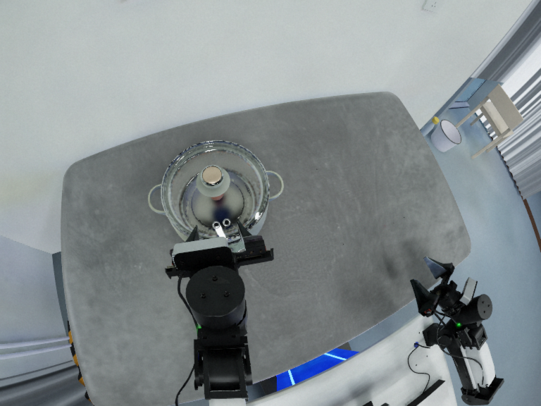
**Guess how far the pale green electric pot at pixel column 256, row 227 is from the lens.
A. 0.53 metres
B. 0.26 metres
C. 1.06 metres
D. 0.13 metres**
A

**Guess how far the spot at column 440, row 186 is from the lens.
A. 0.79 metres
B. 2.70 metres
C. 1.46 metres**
A

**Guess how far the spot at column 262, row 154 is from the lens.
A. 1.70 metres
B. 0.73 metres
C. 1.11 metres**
B

